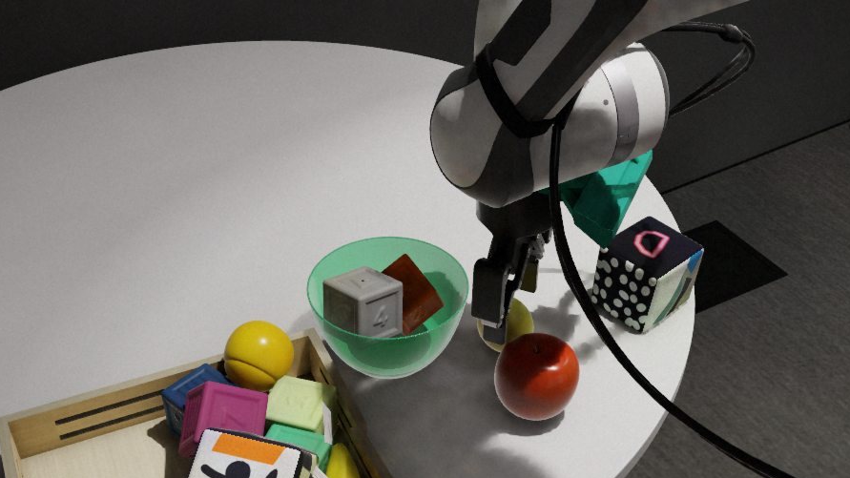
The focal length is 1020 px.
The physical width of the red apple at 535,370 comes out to 2.9 inches.
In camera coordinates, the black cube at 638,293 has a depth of 39.7 inches.
